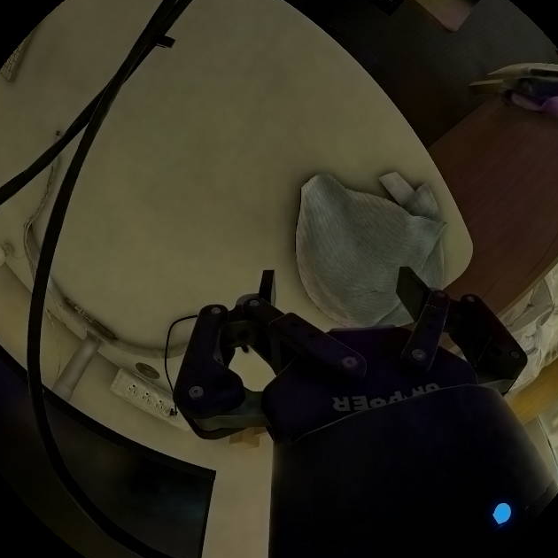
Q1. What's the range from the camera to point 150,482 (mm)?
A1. I'd say 229 mm.

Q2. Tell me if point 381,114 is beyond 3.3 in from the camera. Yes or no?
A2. Yes

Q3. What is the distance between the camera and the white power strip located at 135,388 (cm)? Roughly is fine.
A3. It's about 46 cm away.

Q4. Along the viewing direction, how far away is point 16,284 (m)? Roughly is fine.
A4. Roughly 0.36 m from the viewpoint.

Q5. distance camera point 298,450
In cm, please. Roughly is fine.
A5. That's 4 cm.

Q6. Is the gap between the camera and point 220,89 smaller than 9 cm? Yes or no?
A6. No

